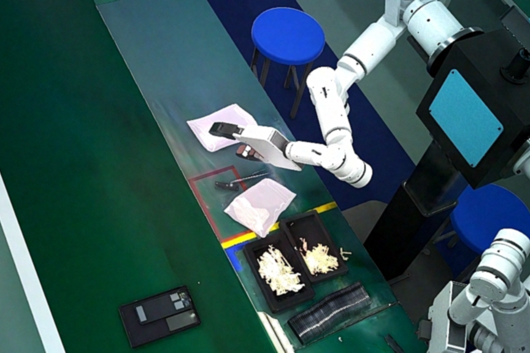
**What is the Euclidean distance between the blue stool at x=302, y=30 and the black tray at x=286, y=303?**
approximately 1.45 m

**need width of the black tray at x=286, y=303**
approximately 0.14 m

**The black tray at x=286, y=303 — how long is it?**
approximately 0.22 m

